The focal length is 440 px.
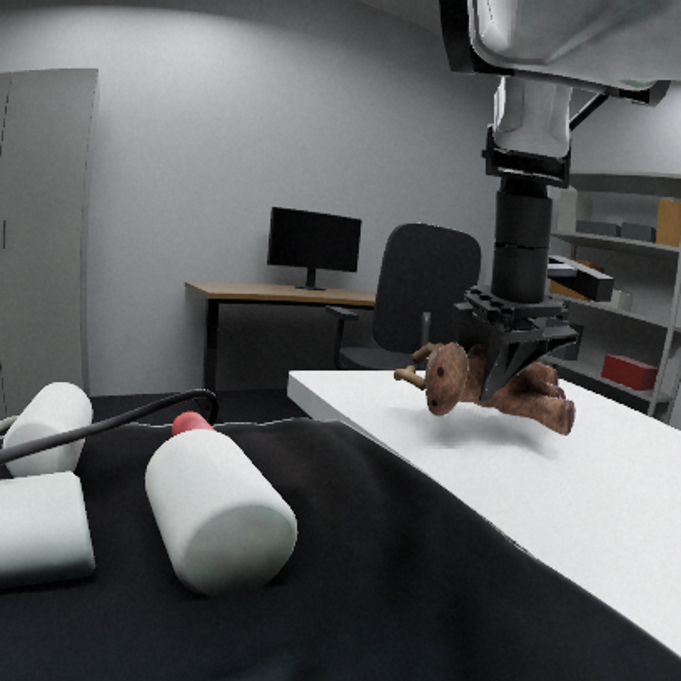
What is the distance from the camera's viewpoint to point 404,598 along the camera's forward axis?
133 mm

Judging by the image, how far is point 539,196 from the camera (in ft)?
1.207

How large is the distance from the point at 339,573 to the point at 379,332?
1.679 metres

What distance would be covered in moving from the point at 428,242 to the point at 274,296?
0.759 metres

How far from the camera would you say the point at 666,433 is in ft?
1.915

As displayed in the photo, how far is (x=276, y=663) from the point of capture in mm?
96

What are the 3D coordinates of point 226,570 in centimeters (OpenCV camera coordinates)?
(-3.5, 7.1, 11.8)

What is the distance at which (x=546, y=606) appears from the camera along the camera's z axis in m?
0.133

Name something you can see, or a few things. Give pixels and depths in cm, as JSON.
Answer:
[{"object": "brown plush moose", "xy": [441, 384], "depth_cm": 37.9}]

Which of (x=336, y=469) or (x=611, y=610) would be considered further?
(x=336, y=469)

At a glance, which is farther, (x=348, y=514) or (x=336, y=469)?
(x=336, y=469)

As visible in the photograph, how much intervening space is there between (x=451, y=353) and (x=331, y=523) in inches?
9.36

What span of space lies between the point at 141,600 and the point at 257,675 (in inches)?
1.88

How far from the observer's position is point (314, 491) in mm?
203

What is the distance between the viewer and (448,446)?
0.413 metres

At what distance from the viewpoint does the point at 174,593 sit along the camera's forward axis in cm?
11.6

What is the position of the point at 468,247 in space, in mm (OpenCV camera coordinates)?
(545, -402, 1787)
